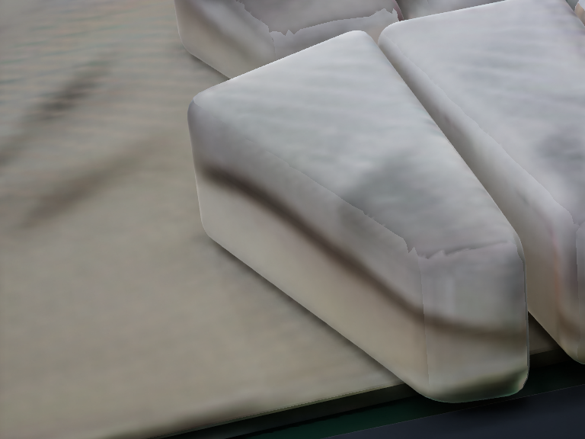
**How far off is point [159, 336] from whoever took this picture? Reply in plain English.**
The camera's distance to point [159, 336] comes out to 48.0 cm.

**Depth check: is point [441, 185] in front of point [466, 21] from the camera's point of view? (Y/N)**
Y.

**How far from the camera would you say point [62, 28] is? Reply in plain English.**
From where the picture was taken, point [62, 28] is about 65.7 cm away.

